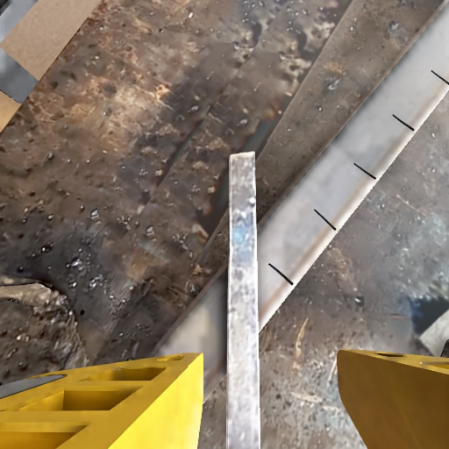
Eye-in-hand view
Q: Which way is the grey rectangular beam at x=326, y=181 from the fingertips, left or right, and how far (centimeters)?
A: It comes to 6.4 centimeters to the right.
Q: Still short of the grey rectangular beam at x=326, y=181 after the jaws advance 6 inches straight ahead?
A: no
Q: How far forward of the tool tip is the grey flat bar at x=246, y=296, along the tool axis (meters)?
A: Roughly 0.067 meters ahead of the tips.
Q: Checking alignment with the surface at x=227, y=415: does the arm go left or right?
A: Easy: left.
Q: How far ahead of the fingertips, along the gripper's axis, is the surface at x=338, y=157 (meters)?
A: Roughly 0.076 meters ahead of the tips.
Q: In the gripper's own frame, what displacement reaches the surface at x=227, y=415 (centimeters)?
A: Move the gripper 1.3 centimeters to the left, 6.7 centimeters down and 6.8 centimeters forward.
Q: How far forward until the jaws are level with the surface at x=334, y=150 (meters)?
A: Looks like 0.075 meters.
